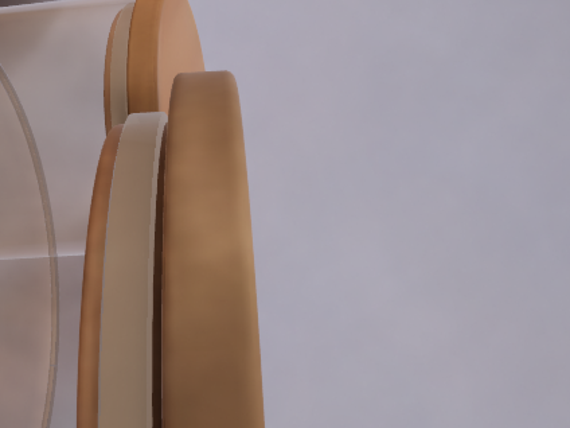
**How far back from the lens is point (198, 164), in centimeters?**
10.4 centimeters

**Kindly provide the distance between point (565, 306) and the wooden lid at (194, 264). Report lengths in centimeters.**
32.6 centimeters

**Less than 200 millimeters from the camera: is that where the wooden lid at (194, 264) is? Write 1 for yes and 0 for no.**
1

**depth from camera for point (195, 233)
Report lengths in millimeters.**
97 millimeters

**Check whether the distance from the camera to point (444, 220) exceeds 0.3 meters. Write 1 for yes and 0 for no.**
1

